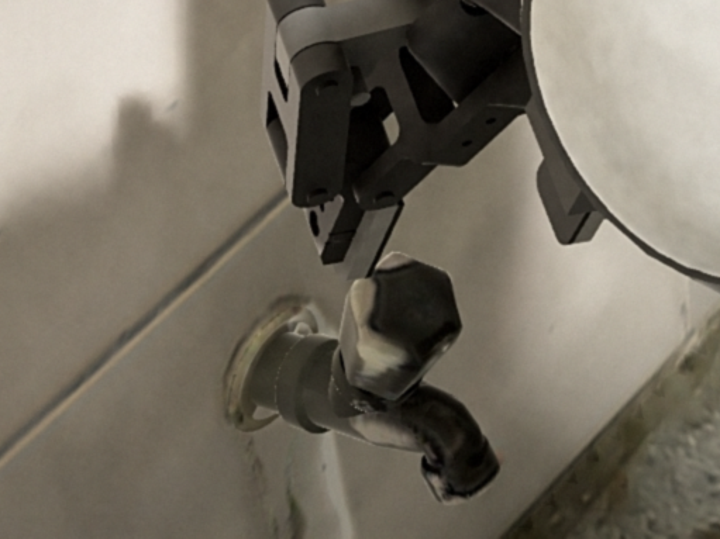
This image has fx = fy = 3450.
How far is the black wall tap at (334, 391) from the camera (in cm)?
95.3
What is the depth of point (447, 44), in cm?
73.8
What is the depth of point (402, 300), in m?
0.873
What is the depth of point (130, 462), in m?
0.895
